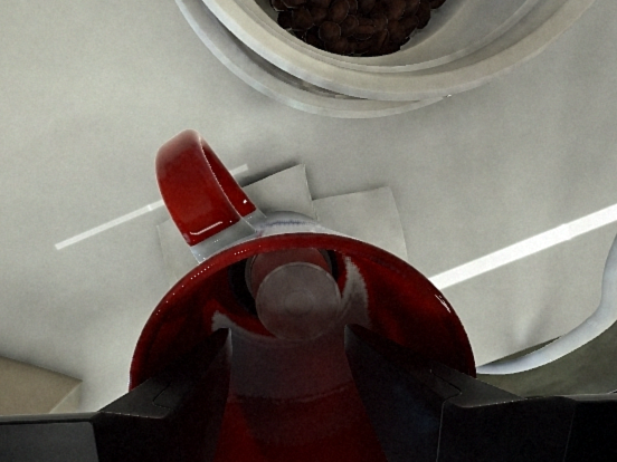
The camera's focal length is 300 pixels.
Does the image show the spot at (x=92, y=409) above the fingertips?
No
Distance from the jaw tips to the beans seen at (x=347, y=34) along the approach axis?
0.036 metres
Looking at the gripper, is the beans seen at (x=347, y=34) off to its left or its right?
Right
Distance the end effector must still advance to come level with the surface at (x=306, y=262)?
0.022 metres
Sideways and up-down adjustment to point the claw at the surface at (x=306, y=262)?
Right 0.009 metres, up 0.023 metres
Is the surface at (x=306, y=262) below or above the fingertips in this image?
Above
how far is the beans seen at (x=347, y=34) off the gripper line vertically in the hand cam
Up 0.115 metres
